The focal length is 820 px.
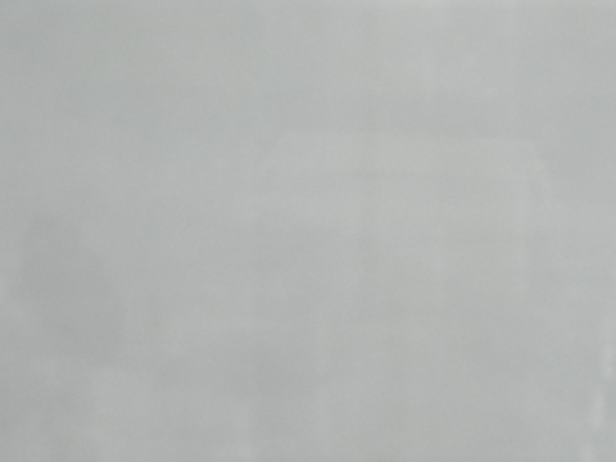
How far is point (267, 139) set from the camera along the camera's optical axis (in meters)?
0.096

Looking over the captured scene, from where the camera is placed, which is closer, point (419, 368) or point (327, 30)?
point (327, 30)

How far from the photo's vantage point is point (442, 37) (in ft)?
0.286

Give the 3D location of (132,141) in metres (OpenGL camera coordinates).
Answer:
(-0.021, 0.011, -0.099)

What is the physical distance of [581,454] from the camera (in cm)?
11.5

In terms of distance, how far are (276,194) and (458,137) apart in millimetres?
23

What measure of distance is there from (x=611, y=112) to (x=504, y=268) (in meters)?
0.023

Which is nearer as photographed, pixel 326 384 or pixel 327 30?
pixel 327 30

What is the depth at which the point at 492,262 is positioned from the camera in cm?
10.1

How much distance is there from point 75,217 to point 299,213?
0.029 metres

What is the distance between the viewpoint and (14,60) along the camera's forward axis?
0.095 metres

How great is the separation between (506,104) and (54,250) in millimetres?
60

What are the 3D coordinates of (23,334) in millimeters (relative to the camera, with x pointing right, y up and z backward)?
(-40, -15, -117)

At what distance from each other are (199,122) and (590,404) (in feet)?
0.210

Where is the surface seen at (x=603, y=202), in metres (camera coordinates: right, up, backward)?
(0.034, 0.003, -0.094)

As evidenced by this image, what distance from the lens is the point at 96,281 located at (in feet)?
0.362

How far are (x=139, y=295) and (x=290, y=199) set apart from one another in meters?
0.026

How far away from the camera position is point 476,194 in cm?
9.6

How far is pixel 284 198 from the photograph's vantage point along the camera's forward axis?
10.0 centimetres

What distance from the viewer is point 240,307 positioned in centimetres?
10.9
